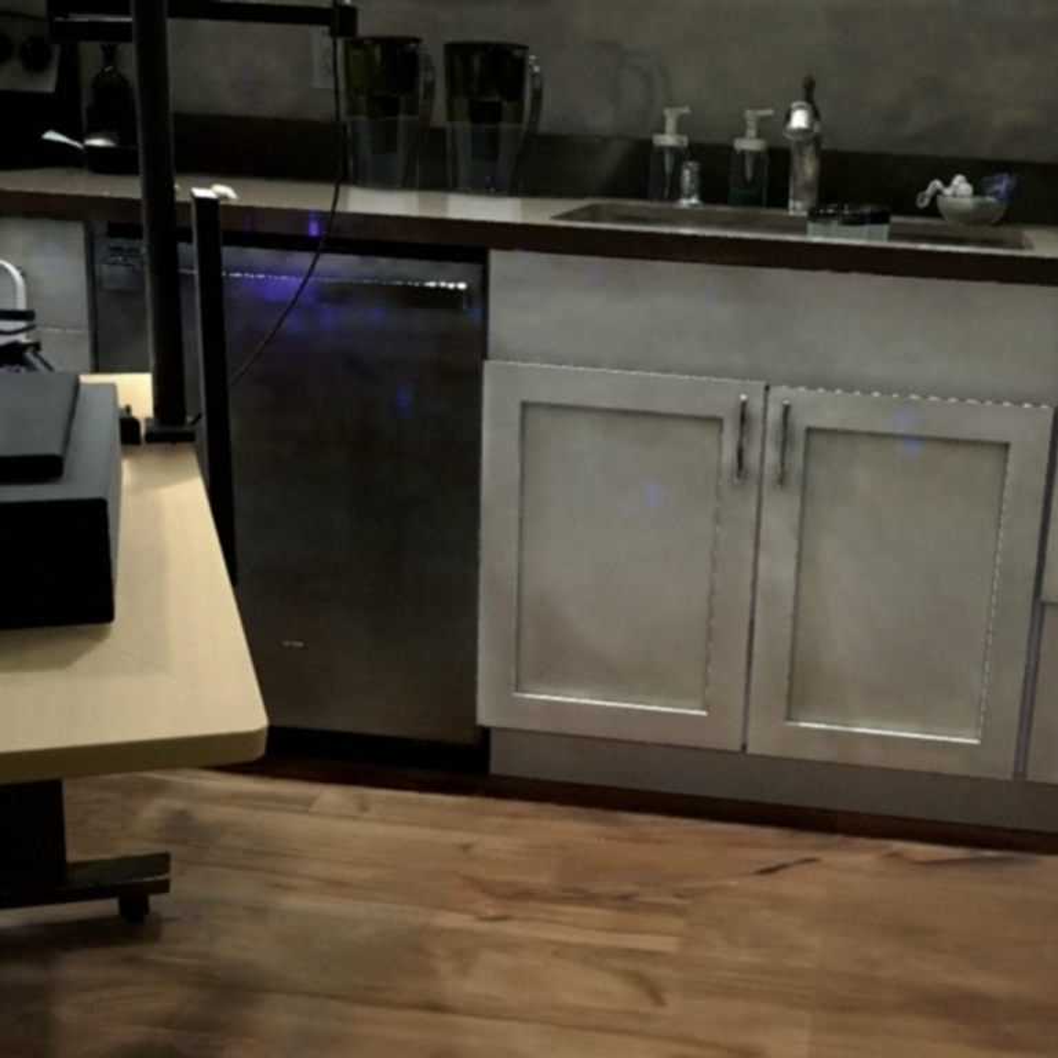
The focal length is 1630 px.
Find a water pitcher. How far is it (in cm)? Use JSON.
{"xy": [374, 137], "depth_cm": 279.6}
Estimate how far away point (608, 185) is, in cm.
292.9
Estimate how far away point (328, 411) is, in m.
2.470
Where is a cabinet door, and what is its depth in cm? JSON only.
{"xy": [617, 577], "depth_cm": 248.8}
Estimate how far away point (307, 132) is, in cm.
297.9
